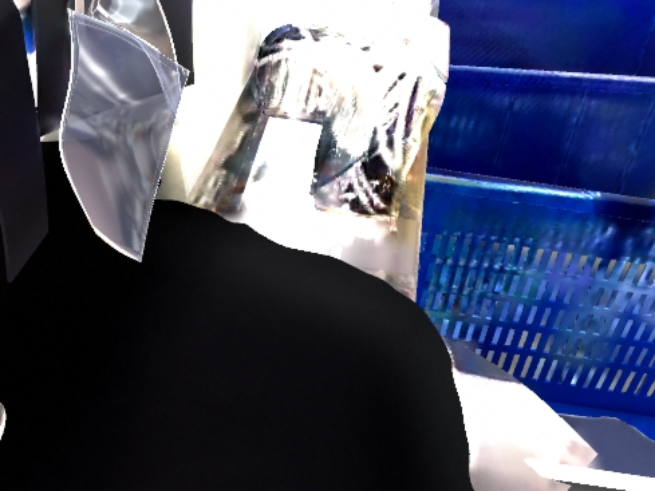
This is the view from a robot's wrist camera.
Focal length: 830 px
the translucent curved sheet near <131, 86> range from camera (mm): 304
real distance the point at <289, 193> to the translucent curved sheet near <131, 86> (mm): 250
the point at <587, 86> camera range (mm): 1551
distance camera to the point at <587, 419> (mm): 1131
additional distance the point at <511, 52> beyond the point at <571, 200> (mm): 864
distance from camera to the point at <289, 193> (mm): 549
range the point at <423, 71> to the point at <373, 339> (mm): 319
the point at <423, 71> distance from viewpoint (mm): 668
